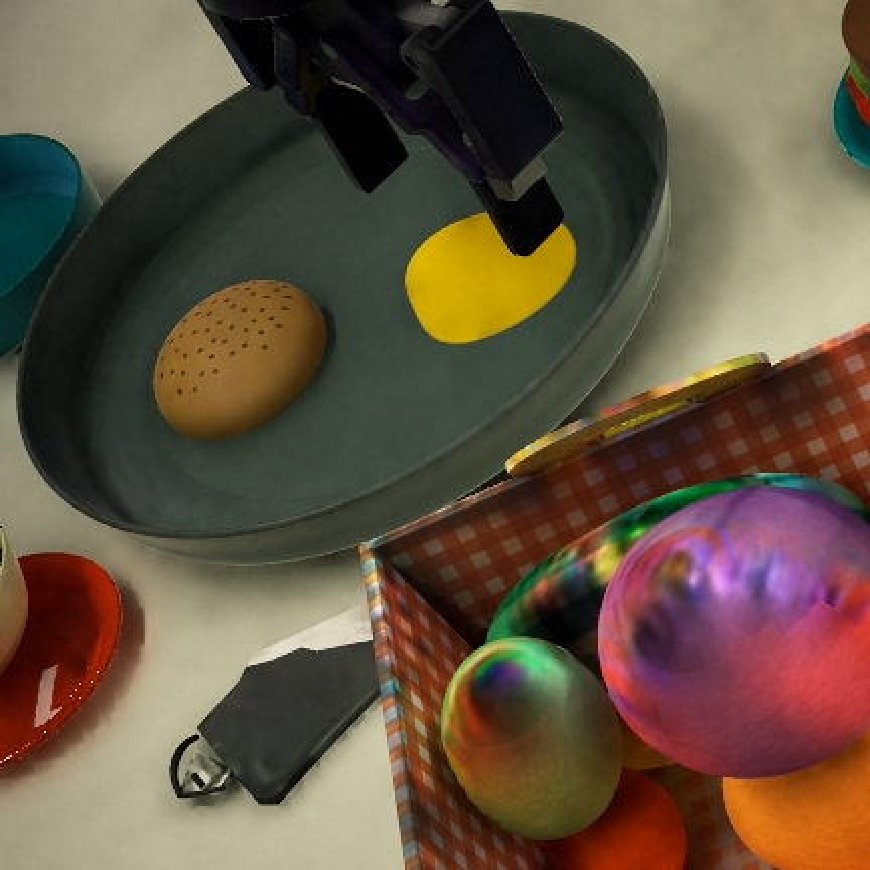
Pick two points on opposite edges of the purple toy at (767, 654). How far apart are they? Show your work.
Real size ≈ 7.4 cm
Endpoints: (692, 503), (821, 761)
Size in pixels = sqrt((821 - 692)^2 + (761 - 503)^2) = 288 px
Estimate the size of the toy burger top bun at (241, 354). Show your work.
Real size ≈ 6.5 cm
Endpoints: (171, 425), (303, 293)
Size in pixels = sqrt((303 - 171)^2 + (425 - 293)^2) = 187 px
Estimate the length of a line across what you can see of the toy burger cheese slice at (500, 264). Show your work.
Real size ≈ 6.1 cm
Endpoints: (412, 309), (569, 231)
Size in pixels = sqrt((569 - 412)^2 + (309 - 231)^2) = 175 px
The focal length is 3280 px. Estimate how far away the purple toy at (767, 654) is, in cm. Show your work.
Distance from the camera = focal length * real size / size in pixels = 3280 * 7.4 / 288 = 84.3 cm
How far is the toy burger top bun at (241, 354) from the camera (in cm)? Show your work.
Distance from the camera = focal length * real size / size in pixels = 3280 * 6.5 / 187 = 114.0 cm
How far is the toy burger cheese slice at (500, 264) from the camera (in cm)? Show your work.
Distance from the camera = focal length * real size / size in pixels = 3280 * 6.1 / 175 = 114.3 cm
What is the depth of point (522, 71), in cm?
102.5
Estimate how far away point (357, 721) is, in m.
1.03
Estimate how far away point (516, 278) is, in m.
1.13
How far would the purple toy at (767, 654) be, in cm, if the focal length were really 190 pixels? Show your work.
Distance from the camera = focal length * real size / size in pixels = 190 * 7.4 / 288 = 4.9 cm
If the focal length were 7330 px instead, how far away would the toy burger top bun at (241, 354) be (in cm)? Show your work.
Distance from the camera = focal length * real size / size in pixels = 7330 * 6.5 / 187 = 254.8 cm
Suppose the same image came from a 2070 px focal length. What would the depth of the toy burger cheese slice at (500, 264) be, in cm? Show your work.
Distance from the camera = focal length * real size / size in pixels = 2070 * 6.1 / 175 = 72.2 cm
